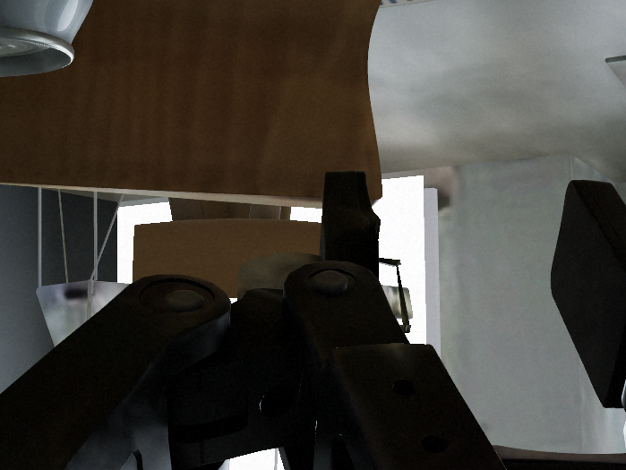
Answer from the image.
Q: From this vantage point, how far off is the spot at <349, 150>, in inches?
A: about 19.5 in
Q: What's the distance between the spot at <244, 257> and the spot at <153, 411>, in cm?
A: about 147.1 cm
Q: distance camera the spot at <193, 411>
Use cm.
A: about 11.9 cm
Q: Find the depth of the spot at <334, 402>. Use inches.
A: about 3.9 in
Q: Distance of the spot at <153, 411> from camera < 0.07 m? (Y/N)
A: N
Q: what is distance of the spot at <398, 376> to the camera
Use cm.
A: about 9.9 cm
